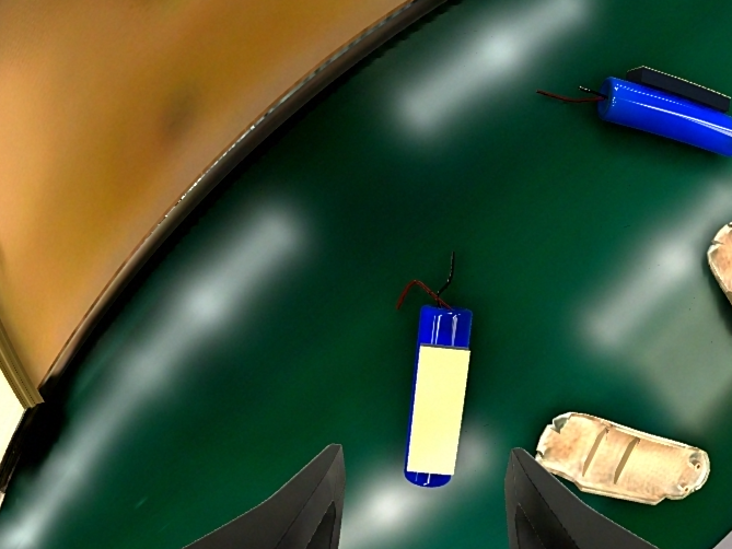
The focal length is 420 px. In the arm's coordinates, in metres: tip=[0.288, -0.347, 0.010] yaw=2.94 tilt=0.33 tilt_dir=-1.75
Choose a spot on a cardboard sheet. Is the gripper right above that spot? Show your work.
Cardboard sheet: at (201, 56)
Going straight down, the gripper lands at: (426, 421)
Error right in the image ≈ -0.095 m
Error up in the image ≈ 0.136 m
Image right, in the arm's axes = (cos(yaw), sin(yaw)) = (cos(2.94), sin(2.94)) = (-0.980, 0.200)
Image up, in the arm's axes = (-sin(yaw), cos(yaw)) = (-0.200, -0.980)
Move = error right × image right + error up × image up = -0.095 × (-0.980, 0.200) + 0.136 × (-0.200, -0.980) = (0.066, -0.152) m
Target = tip + move = (0.288, -0.347) + (0.066, -0.152) = (0.354, -0.499) m
Length of the move = √(0.066² + (-0.152)²) = 0.166 m
Lined up (within 0.02 m)? 0.166 ≥ 0.02, so no
